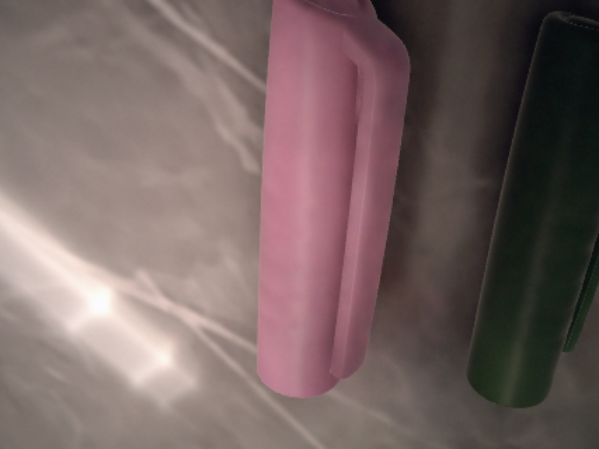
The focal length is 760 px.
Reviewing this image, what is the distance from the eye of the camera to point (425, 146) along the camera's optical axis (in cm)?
10.6

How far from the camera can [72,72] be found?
96mm

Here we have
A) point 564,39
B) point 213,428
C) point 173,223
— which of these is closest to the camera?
point 564,39

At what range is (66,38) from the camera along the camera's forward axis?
9.4 cm

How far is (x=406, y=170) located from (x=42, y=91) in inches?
1.99

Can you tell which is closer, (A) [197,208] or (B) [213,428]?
(A) [197,208]

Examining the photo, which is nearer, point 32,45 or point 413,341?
point 32,45

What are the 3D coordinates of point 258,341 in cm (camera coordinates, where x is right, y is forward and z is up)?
(-0.6, 11.2, -1.7)

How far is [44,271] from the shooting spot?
11.2cm

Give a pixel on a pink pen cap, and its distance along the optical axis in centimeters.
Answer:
(316, 293), 10.1 centimeters

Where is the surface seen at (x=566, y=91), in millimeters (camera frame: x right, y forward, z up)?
(32, 91, 16)

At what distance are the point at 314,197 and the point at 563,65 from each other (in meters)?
0.033

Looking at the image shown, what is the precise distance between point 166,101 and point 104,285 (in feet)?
0.104

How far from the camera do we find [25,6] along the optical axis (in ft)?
0.300

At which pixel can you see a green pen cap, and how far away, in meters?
[585, 114], 0.091 meters

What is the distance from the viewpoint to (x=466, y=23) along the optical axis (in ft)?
0.319

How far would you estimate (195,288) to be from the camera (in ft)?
0.379

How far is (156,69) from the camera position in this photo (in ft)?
0.318

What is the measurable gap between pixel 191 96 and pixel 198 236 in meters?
0.022
